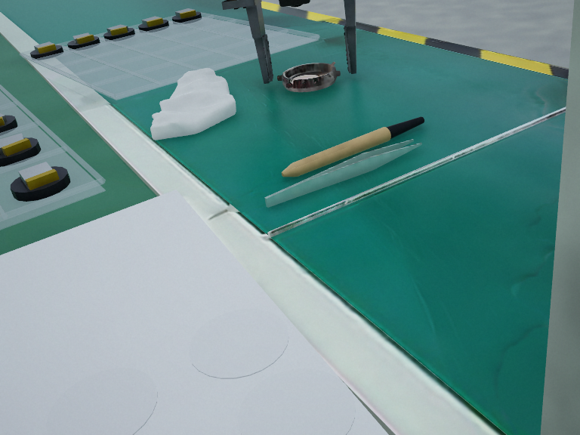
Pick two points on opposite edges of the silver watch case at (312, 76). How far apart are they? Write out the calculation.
Actual size: about 5.0 cm
Opposite edges: (282, 81), (340, 73)
Size in the image = sqrt((340 - 282)^2 + (81 - 73)^2) = 59 px
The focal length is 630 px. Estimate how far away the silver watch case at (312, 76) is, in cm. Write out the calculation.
Distance = focal length * actual size / size in the image = 630 * 5.0 / 59 = 53.4 cm
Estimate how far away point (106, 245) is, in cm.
34.5
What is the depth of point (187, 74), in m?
0.587
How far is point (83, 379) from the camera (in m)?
0.254
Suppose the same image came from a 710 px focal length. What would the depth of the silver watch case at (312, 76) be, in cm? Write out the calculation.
Distance = focal length * actual size / size in the image = 710 * 5.0 / 59 = 60.2 cm
